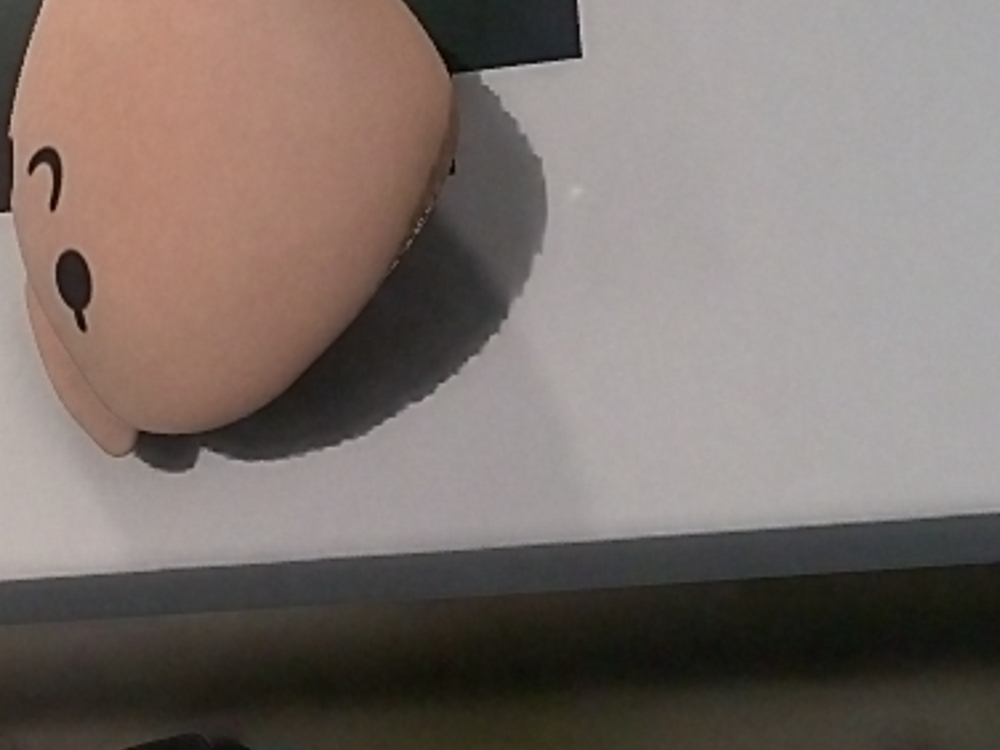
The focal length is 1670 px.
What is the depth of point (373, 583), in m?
0.31
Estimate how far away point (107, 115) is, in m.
0.26
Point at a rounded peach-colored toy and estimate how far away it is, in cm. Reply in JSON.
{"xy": [211, 155], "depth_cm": 25.3}
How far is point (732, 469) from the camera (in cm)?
30.2
